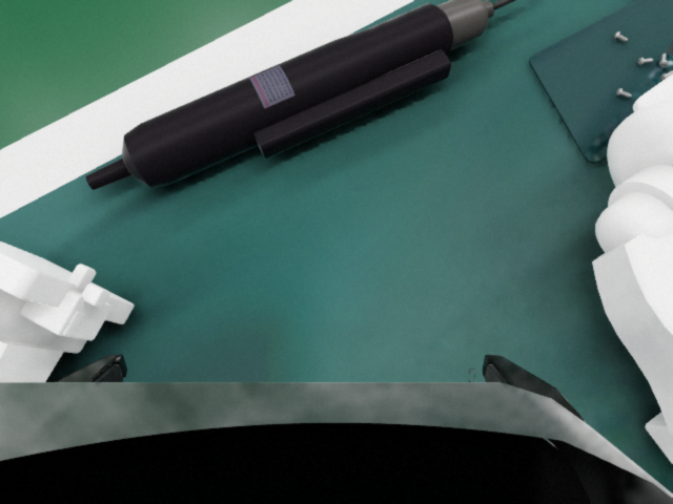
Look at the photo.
Q: Which one is deeper in the image, the black screwdriver seen at <313, 99> or the spot at <391, 16>?
A: the spot at <391, 16>
Q: Measure the black screwdriver seen at <313, 99> to the spot at <475, 75>, straight line. (Unit: cm)
A: 9.9 cm
Q: Tell me the distance from the camera to the spot at <344, 227>. (Unit: cm)
A: 28.2 cm
Q: Could you estimate how far the spot at <447, 295> is from the camera, in cm?
A: 26.9 cm
Q: From the camera, how far is the spot at <583, 118>, in cm?
A: 29.2 cm
Q: how far away is the spot at <447, 295> from the spot at <44, 29>
(Unit: cm)
A: 28.7 cm
